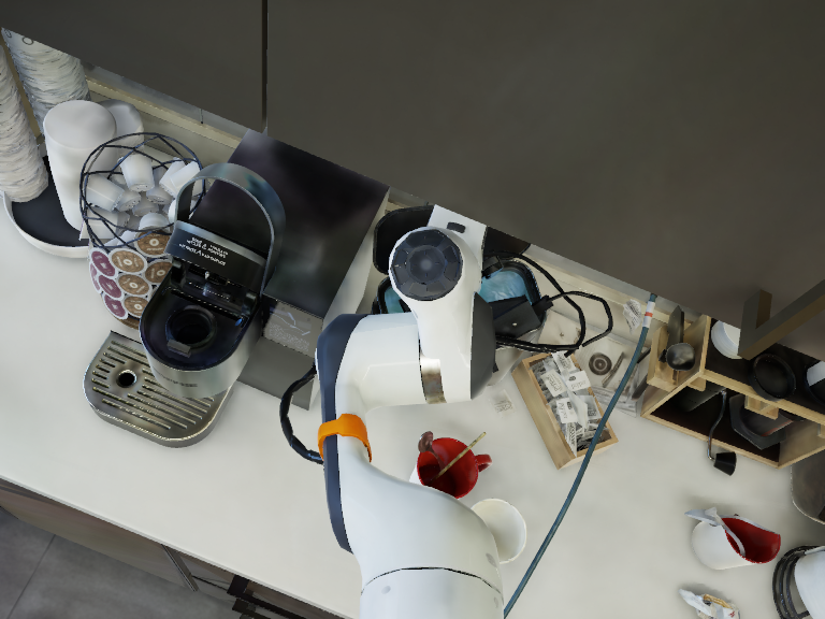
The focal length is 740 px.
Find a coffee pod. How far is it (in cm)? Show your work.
Position in the image: (96, 258)
Endpoints: (92, 248), (114, 279)
Size in pixels = √((114 - 92)² + (279 - 248)²) = 38 px
Real size ≈ 5.0 cm
Distance from the camera = focal length × real size / size in pixels = 740 × 5.0 / 38 = 97.4 cm
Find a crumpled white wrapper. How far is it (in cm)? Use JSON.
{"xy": [710, 608], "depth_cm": 108.8}
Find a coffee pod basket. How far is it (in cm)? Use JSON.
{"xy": [131, 190], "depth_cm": 106.3}
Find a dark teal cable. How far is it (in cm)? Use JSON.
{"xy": [651, 308], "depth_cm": 107.5}
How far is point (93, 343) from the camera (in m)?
1.149
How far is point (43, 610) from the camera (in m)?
1.726
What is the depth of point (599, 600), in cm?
110.9
